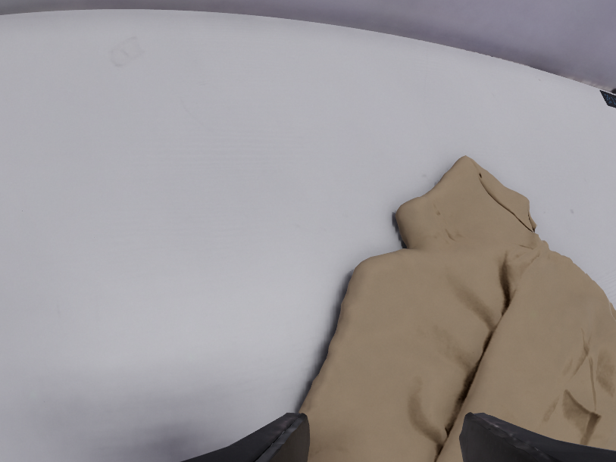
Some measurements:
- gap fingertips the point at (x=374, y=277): 15.2 centimetres
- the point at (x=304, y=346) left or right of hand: left
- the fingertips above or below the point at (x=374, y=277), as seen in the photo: below
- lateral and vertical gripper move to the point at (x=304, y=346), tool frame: left by 4.2 centimetres, then down by 9.0 centimetres
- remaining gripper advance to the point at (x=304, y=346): 11.8 centimetres
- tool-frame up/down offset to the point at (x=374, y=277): down by 5.3 centimetres
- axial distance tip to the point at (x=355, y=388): 9.3 centimetres
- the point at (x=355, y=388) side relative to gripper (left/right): left
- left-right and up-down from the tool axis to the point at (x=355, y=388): left by 1.0 centimetres, then down by 10.0 centimetres
